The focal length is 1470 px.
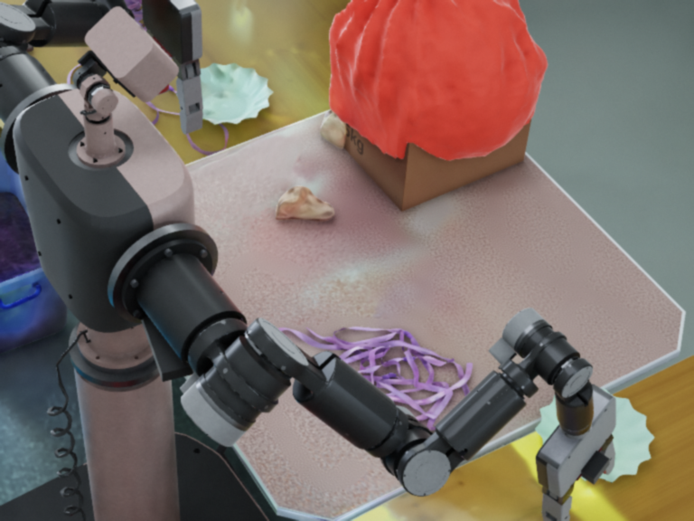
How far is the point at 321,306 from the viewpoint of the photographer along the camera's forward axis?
261.7cm

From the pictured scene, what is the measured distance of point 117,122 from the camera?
2.116m

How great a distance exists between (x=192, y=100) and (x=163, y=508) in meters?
0.729

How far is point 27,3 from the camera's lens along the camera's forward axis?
94.76 inches

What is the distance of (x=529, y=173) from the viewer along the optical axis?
9.454 feet

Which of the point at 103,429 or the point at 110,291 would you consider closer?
the point at 110,291

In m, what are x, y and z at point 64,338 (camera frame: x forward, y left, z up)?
(3.513, 0.674, -0.187)

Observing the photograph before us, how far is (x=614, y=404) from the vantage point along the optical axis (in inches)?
84.26

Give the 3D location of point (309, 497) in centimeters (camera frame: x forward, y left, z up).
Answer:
(233.6, 6.0, -37.6)

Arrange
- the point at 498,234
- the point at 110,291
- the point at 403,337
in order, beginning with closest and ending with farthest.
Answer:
1. the point at 110,291
2. the point at 403,337
3. the point at 498,234

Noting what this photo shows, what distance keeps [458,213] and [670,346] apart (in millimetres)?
479

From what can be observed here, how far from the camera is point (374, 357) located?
2.511 m

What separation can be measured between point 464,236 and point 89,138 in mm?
924

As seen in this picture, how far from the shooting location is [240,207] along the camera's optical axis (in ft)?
9.116

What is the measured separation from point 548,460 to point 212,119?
118.4 centimetres

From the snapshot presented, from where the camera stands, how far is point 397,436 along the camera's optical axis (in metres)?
1.996

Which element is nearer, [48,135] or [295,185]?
[48,135]
